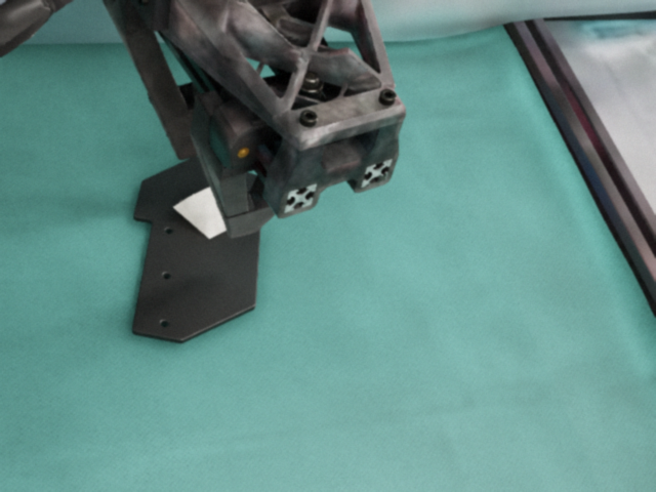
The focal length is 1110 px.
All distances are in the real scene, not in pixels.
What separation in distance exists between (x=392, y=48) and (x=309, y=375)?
21.4 cm

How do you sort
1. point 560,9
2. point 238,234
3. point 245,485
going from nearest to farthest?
1. point 245,485
2. point 238,234
3. point 560,9

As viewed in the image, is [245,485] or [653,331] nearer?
[245,485]

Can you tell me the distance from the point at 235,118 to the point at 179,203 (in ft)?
0.407

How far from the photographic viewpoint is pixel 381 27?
0.568 m

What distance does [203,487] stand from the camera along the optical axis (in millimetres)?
403

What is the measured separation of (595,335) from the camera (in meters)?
0.487

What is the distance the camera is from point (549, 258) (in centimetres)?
51.1

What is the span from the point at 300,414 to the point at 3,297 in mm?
126

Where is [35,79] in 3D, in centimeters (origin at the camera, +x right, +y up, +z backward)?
(-13.7, 7.8, -51.6)

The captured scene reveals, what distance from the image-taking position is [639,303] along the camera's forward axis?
1.624 ft

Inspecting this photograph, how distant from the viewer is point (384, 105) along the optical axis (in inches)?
13.69

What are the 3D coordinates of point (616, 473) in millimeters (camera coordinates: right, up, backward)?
(116, -91, -445)

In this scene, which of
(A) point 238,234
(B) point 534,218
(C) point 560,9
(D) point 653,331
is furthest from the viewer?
(C) point 560,9

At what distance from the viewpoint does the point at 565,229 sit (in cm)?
52.2

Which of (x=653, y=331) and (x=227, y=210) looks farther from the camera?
(x=653, y=331)

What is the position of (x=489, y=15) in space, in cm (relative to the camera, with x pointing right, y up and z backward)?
(8.5, 12.2, -58.5)

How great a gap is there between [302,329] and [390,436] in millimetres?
58

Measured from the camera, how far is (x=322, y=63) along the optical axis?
0.354m

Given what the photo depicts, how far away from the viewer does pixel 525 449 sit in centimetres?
44.3

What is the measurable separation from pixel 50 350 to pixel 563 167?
10.31 inches

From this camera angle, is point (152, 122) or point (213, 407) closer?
point (213, 407)

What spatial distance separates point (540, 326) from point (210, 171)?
179mm
